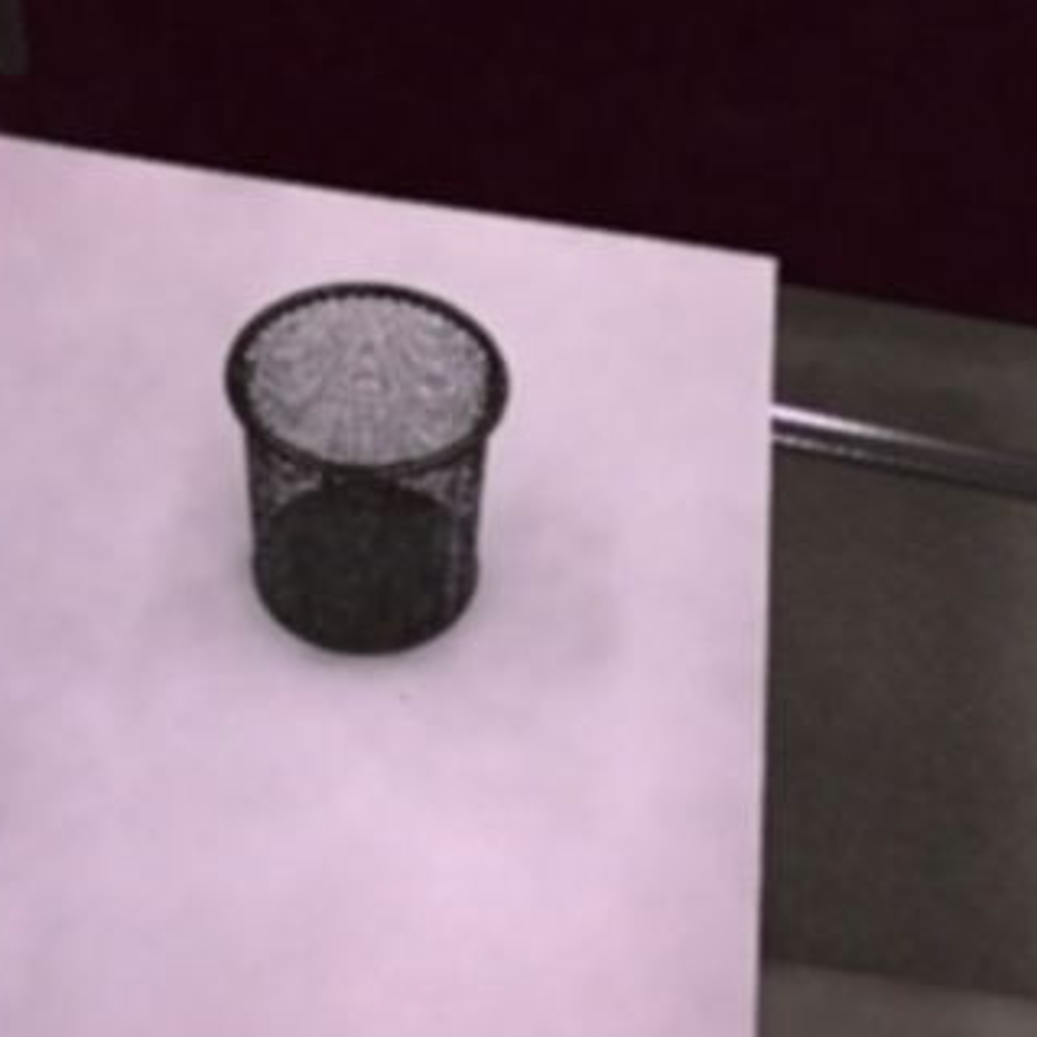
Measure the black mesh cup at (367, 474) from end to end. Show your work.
Actual size ≈ 13.0 cm
Edges: (367, 282), (367, 656)
Size in the image = 656 - 282 = 374 px
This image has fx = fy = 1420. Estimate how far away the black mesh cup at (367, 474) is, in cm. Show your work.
Depth = focal length · actual size / size in the image = 1420 · 13.0 / 374 = 49.4 cm
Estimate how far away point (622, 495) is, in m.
0.58
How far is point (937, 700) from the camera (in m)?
1.35
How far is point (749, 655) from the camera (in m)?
0.54
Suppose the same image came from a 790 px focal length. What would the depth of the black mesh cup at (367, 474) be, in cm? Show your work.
Depth = focal length · actual size / size in the image = 790 · 13.0 / 374 = 27.5 cm
